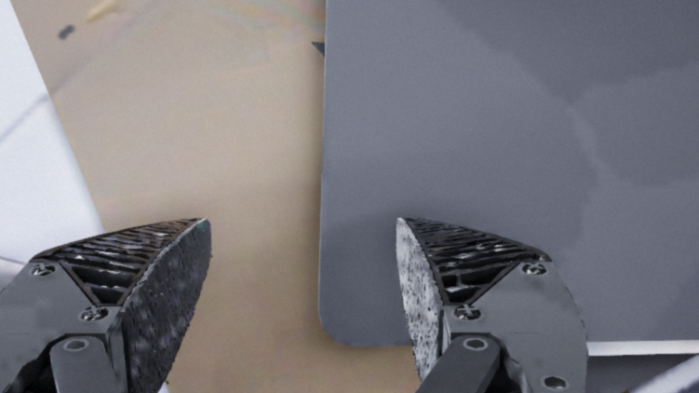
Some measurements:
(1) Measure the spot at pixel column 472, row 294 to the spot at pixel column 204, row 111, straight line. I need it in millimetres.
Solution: 120 mm
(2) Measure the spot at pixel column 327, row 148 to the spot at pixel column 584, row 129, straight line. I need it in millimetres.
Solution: 80 mm
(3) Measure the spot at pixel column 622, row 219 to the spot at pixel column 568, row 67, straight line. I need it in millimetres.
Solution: 51 mm
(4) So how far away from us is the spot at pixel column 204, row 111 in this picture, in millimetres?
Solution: 235 mm
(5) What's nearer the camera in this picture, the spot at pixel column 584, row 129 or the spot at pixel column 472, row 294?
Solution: the spot at pixel column 472, row 294
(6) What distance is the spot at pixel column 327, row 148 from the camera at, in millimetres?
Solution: 224 mm
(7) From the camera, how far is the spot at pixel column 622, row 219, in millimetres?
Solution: 242 mm
